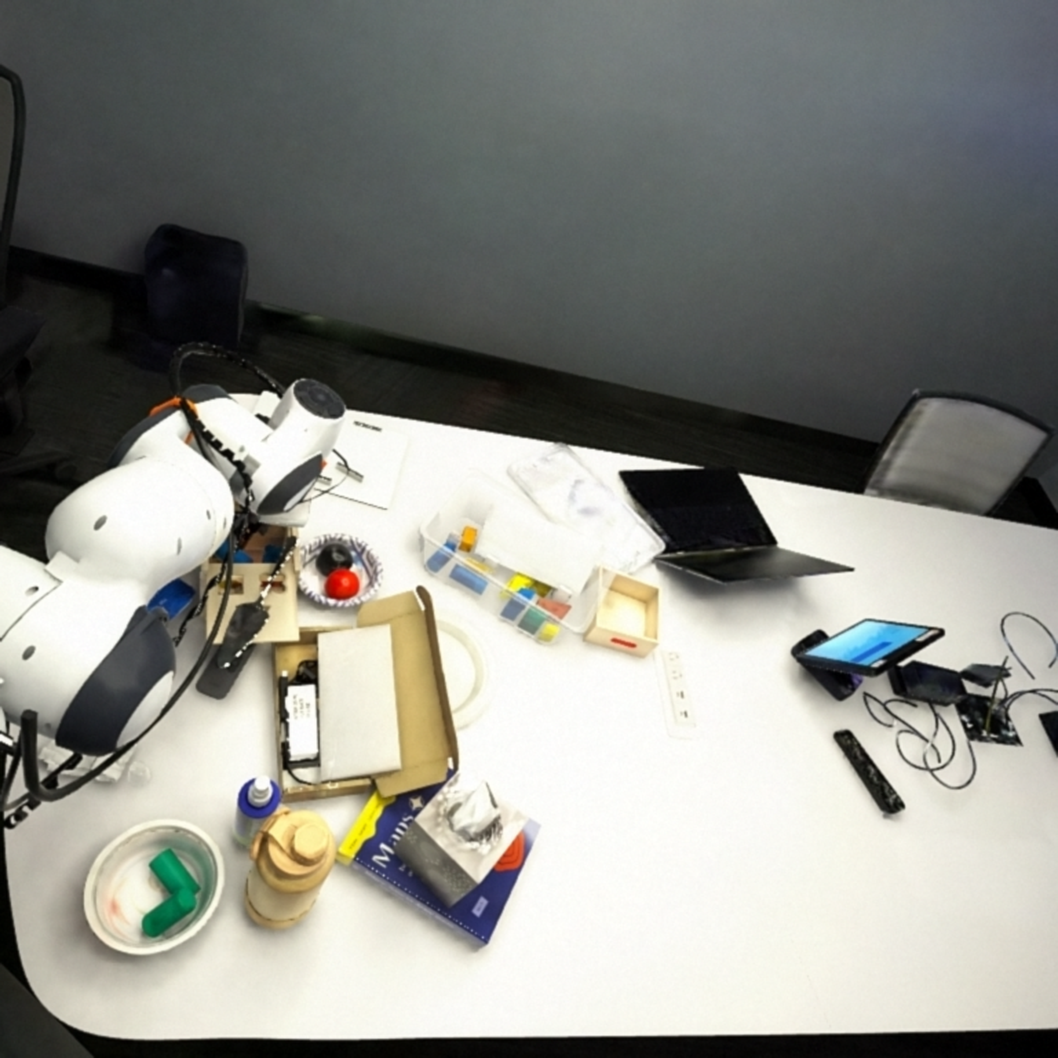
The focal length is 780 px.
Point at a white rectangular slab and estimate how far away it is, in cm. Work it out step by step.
Position in the image: (347, 695)
Endpoints: (350, 629), (361, 776)
Size in pixels = √((361 − 350)² + (776 − 629)²) = 147 px
True size ≈ 23.3 cm
Depth = focal length × true size / size in pixels = 780 × 23.3 / 147 = 123.6 cm
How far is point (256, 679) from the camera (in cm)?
120.6
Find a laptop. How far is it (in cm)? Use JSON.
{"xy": [722, 507], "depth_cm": 179.8}
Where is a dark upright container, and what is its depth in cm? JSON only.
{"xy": [215, 274], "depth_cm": 236.6}
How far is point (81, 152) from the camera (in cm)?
225.7
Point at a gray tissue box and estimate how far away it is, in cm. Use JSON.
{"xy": [452, 863], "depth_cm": 98.1}
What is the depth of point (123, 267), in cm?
256.2
